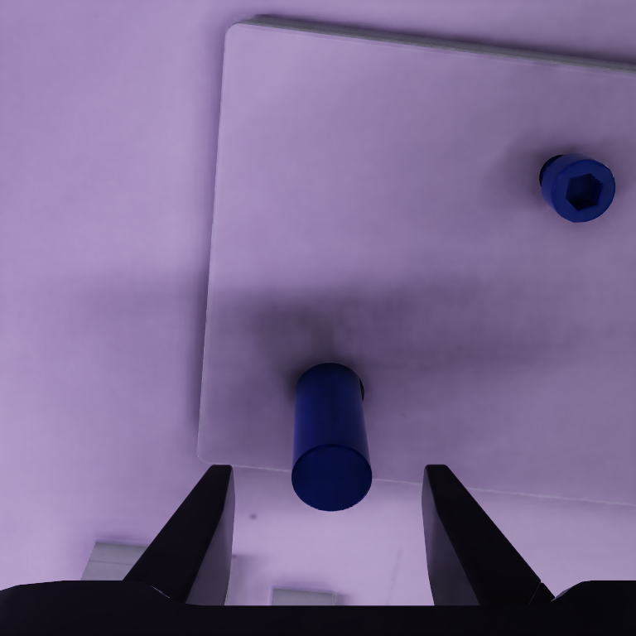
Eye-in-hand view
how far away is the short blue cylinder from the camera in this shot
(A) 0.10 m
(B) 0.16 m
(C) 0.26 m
B
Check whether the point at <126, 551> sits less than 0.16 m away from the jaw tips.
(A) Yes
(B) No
A
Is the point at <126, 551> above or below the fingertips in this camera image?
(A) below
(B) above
A
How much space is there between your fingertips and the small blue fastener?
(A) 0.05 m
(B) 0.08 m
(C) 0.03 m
B
